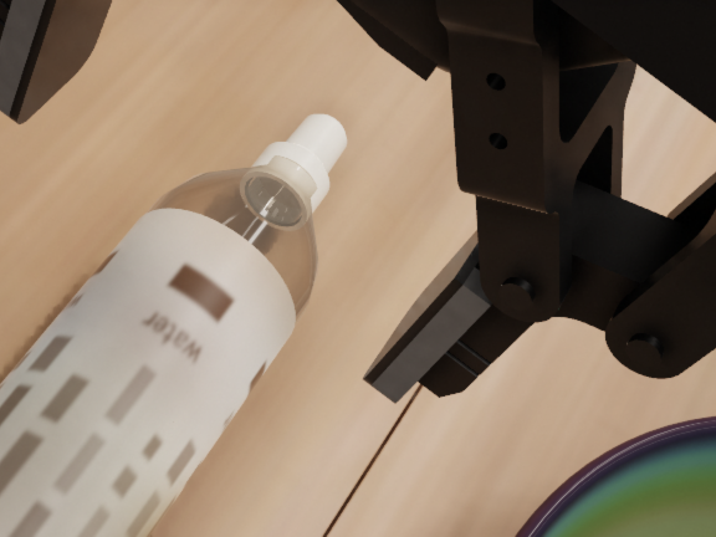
Tell me how far into the scene the white patterned container at (136, 368) sits, measured from the camera. Measure in centimeters. No need to be exact.
Answer:
roughly 33 cm
Is the point at (376, 485) less than 20 cm out from the lens? Answer yes or no.
Answer:
no
The point at (112, 279) from the white patterned container at (136, 368), distance? Measure in centimeters. No need to be exact.
Answer:
roughly 3 cm
